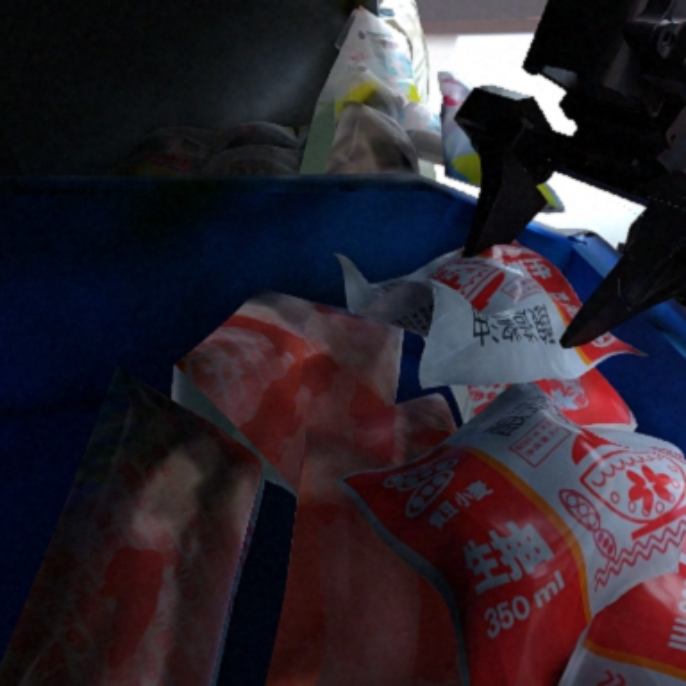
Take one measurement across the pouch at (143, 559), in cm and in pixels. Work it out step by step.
True size ~ 7.0 cm
Endpoints: (55, 525), (235, 596)
Size in the image = sqrt((235 - 55)**2 + (596 - 525)**2) = 193 px
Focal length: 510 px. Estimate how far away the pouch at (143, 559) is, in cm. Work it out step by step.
Distance from the camera = focal length * true size / size in the image = 510 * 7.0 / 193 = 18.5 cm
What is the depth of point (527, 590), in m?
0.146
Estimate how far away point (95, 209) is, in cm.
27.4
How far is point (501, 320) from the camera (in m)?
0.215
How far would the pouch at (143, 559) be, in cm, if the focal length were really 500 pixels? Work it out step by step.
Distance from the camera = focal length * true size / size in the image = 500 * 7.0 / 193 = 18.1 cm
